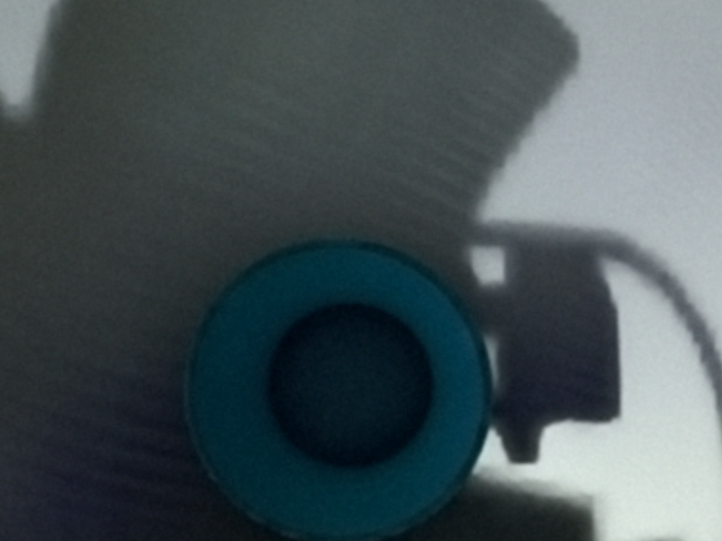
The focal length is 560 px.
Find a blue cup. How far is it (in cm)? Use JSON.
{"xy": [295, 414], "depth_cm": 13.9}
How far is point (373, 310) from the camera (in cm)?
14.4
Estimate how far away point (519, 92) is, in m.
0.16
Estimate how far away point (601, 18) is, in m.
0.16
